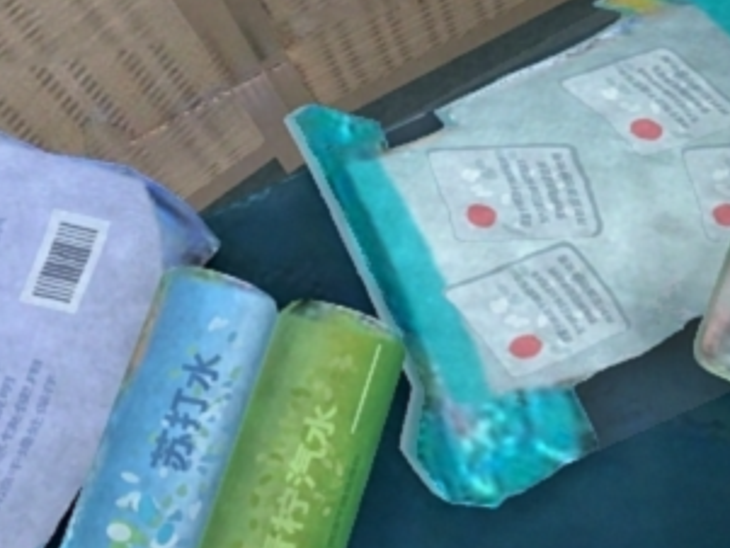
Looking at this photo, what's the depth of the green can seen at (321, 384)? Answer in cm. Number only.

43.7

Looking at this photo, what's the depth of point (702, 107)? Answer in cm. Number only.

47.0

Looking at this photo, what's the depth of point (40, 423)? Answer in cm. Number only.

44.8

Looking at this photo, what's the depth of point (503, 8)? Answer in cm. Number only.

131.8

Looking at this photo, what's the depth of point (425, 40)? Answer in cm. Number only.

130.9

Looking at this photo, what's the depth of point (110, 233)? Answer in cm. Number only.

48.7

Who's farther from the camera here, point (49, 23) or point (122, 178)?

point (49, 23)

